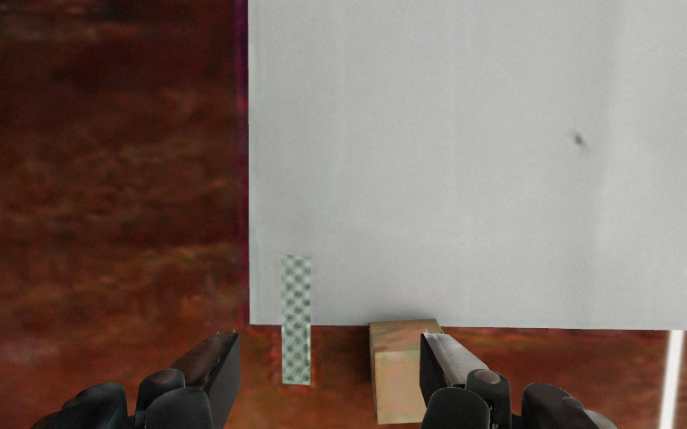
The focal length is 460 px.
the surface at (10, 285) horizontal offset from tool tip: 0.140 m left
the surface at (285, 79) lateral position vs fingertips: 0.019 m left
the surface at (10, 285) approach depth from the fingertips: 0.045 m
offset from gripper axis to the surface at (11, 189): 0.134 m left; 0.049 m up
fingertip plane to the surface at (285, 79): 0.046 m
